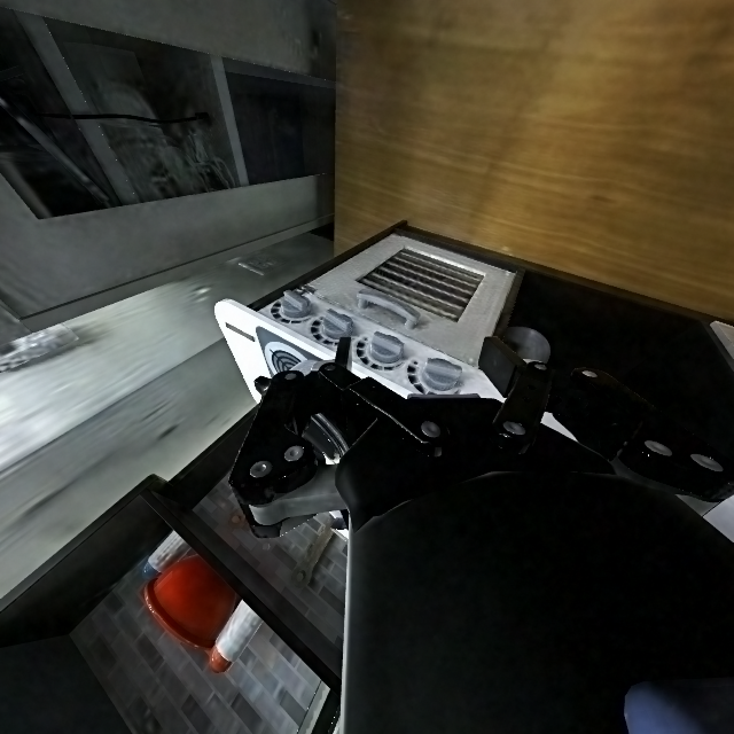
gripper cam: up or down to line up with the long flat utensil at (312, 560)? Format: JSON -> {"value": "down"}
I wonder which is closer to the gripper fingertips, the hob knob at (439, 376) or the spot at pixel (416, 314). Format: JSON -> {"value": "hob knob at (439, 376)"}
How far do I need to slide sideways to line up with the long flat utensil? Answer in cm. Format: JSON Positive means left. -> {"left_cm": 11.3}
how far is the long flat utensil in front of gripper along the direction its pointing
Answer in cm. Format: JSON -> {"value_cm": 1.1}
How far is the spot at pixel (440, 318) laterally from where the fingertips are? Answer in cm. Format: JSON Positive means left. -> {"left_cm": -8.3}
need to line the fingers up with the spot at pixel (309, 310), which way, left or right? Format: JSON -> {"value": "left"}
